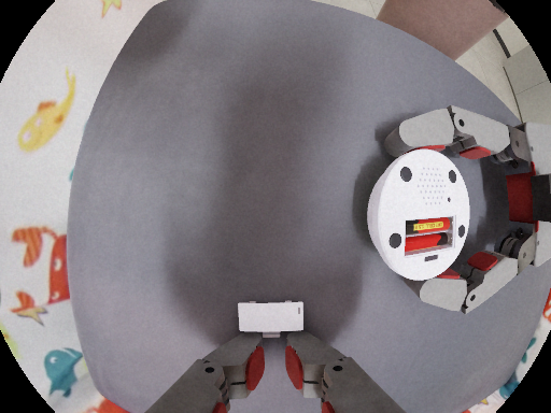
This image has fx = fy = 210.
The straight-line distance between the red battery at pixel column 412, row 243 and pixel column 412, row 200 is 2.8 centimetres.
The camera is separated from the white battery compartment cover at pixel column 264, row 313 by 14.6 centimetres.
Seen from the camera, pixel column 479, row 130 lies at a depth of 9.6 centimetres.
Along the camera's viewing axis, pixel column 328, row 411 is 6.1 centimetres out.
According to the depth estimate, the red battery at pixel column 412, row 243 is 11.2 centimetres from the camera.
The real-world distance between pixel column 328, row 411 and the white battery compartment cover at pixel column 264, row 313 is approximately 9.2 centimetres.
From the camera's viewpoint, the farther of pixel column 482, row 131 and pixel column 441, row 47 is pixel column 441, row 47.
